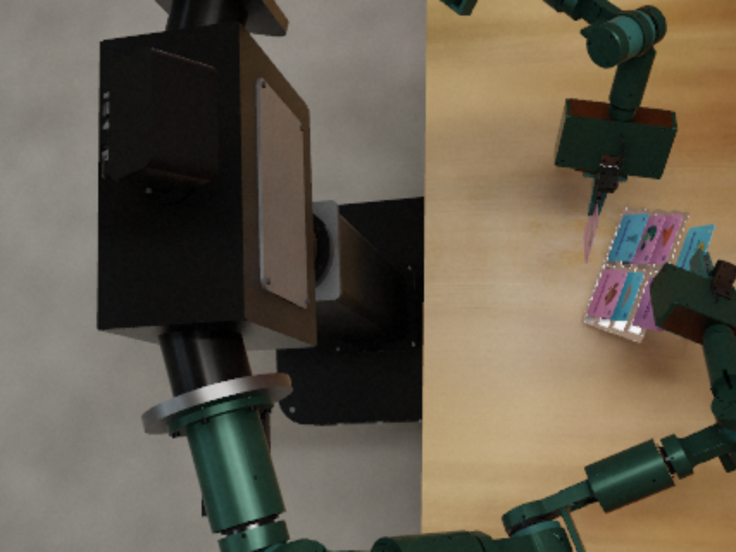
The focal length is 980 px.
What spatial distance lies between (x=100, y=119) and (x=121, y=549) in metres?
1.704

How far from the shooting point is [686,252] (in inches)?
56.00

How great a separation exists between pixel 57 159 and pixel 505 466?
5.514 feet

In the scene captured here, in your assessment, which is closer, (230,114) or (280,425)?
(230,114)

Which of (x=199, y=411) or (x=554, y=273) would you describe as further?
(x=554, y=273)

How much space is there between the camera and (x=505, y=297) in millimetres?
1634

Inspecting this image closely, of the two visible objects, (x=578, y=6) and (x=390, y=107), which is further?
(x=390, y=107)

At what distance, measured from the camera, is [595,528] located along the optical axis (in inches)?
60.81

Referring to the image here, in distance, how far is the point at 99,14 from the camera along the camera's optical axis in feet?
9.030

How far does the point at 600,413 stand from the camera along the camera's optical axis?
157.2 centimetres

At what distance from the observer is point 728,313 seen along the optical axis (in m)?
1.246

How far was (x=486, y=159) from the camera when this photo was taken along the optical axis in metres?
1.680

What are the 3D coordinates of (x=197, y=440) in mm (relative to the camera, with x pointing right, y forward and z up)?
(-180, 1026, -173)

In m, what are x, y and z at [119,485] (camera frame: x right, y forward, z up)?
(-0.640, 2.505, -0.540)

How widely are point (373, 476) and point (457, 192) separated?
0.945 metres

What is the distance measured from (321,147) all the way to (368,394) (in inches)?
30.92

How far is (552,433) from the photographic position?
1.582m
